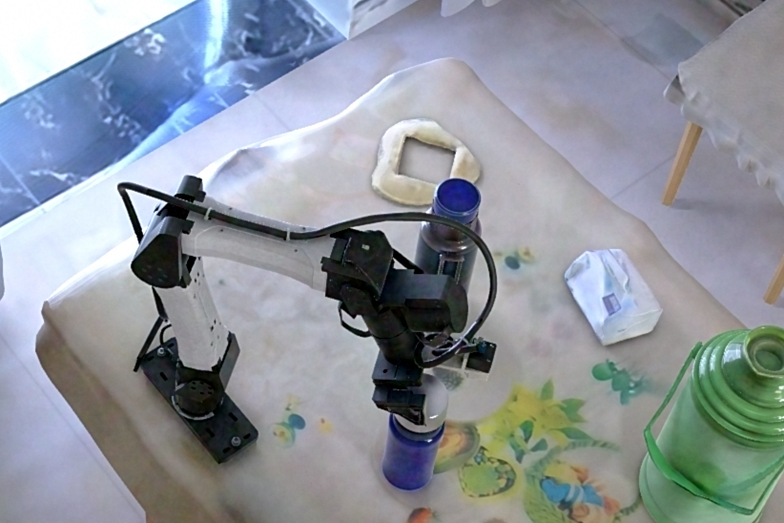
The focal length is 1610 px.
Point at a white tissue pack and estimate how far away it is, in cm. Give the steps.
Position in the image: (625, 293)
Edge pixels: (586, 250), (638, 335)
Size in pixels = √((638 − 586)² + (335 − 250)²) = 100 px
Real size ≈ 14.3 cm
Distance from the camera = focal length × real size ÷ size in pixels = 1610 × 14.3 ÷ 100 = 230.2 cm
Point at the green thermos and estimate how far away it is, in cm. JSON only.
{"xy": [716, 470], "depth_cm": 201.6}
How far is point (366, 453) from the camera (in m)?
2.235
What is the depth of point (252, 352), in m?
2.331
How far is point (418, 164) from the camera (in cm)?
255.3
